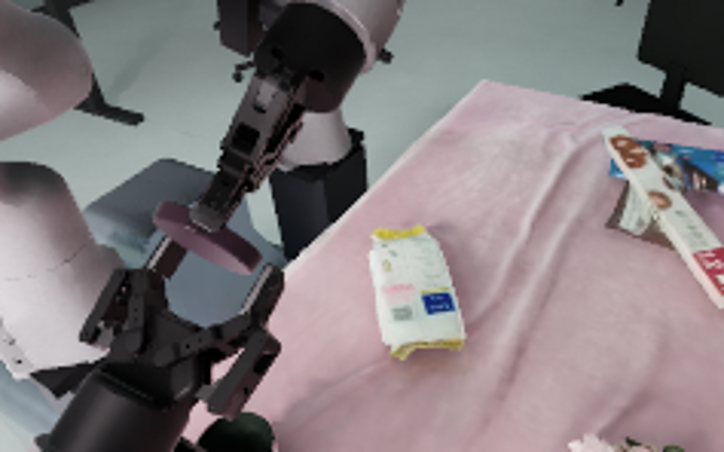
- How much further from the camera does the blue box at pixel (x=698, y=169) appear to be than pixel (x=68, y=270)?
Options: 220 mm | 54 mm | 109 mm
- 220 mm
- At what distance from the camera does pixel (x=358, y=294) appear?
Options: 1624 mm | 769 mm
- 769 mm
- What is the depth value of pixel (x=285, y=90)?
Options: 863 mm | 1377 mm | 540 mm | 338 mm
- 338 mm
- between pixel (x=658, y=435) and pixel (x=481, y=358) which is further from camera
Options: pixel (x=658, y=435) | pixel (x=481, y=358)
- pixel (x=481, y=358)
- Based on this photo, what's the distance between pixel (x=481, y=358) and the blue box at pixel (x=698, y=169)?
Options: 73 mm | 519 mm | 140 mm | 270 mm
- 519 mm
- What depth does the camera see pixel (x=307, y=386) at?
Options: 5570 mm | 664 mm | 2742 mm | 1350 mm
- 664 mm
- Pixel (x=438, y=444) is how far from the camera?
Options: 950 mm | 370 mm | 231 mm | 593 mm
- 593 mm
